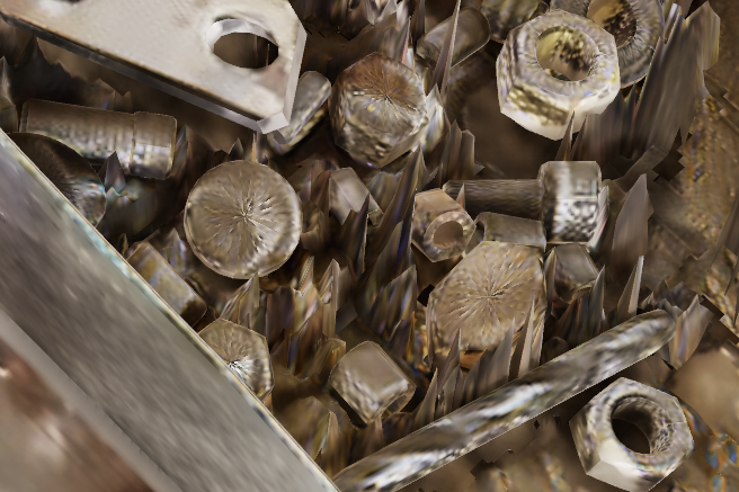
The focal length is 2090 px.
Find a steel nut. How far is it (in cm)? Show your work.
Pixel: (588, 431)
Edges: (585, 473), (676, 397)
Span in the image = sqrt((676 - 585)^2 + (473 - 397)^2) = 119 px
Physical span: about 1.6 cm
Distance from the camera = focal length * physical span / span in the image = 2090 * 1.6 / 119 = 28.1 cm
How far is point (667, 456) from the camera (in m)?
0.27
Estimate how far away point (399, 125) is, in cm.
28.6
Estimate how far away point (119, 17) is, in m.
0.28
